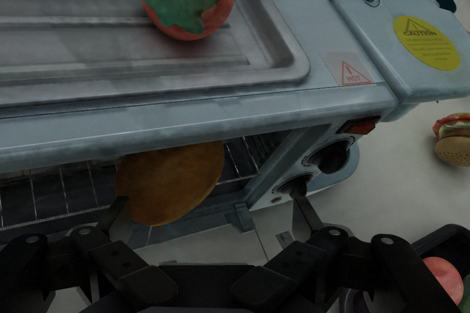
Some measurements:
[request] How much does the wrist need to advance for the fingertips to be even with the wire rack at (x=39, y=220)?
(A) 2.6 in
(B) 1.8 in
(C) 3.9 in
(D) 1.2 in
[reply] (D) 1.2 in
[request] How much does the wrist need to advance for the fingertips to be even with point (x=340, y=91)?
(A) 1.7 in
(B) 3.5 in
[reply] (A) 1.7 in
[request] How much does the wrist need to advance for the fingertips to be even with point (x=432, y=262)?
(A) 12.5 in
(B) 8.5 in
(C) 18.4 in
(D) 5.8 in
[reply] (D) 5.8 in
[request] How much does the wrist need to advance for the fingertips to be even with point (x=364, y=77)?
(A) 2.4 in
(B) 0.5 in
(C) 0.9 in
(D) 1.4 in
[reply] (A) 2.4 in
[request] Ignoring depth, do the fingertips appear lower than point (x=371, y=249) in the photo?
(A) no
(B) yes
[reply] (A) no
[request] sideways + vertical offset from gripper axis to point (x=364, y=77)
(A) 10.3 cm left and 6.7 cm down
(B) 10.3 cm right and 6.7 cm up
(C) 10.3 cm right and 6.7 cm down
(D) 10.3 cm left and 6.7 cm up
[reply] (B) 10.3 cm right and 6.7 cm up
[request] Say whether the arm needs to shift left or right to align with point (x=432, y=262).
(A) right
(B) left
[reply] (A) right
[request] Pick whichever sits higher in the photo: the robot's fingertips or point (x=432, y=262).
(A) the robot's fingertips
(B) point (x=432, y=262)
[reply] (A) the robot's fingertips
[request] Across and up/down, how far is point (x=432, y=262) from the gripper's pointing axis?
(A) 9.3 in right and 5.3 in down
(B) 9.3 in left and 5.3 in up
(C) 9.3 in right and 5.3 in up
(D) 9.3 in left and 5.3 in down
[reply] (A) 9.3 in right and 5.3 in down
